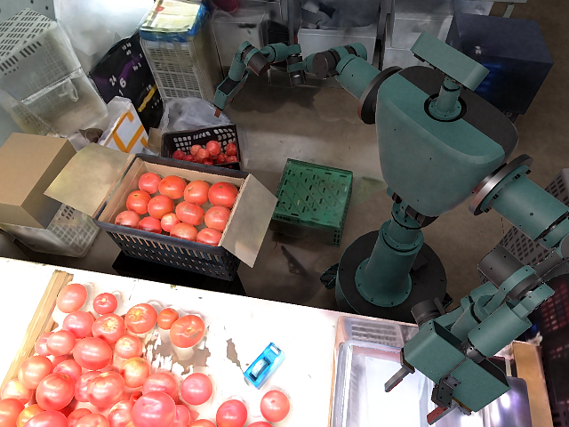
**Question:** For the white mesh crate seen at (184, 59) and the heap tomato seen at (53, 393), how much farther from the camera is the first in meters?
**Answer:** Around 1.51 m

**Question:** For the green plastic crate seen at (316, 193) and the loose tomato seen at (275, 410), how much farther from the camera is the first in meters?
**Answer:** Around 1.20 m

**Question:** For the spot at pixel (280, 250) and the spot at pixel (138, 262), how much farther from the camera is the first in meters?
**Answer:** Around 0.66 m

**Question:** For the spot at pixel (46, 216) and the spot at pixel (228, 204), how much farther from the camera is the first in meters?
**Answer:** Around 0.48 m

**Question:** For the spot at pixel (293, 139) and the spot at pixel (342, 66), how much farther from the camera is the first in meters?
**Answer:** Around 1.54 m

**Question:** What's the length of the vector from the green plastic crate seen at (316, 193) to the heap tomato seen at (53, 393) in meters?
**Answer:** Around 1.51 m

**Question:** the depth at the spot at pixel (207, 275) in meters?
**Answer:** Around 1.43 m

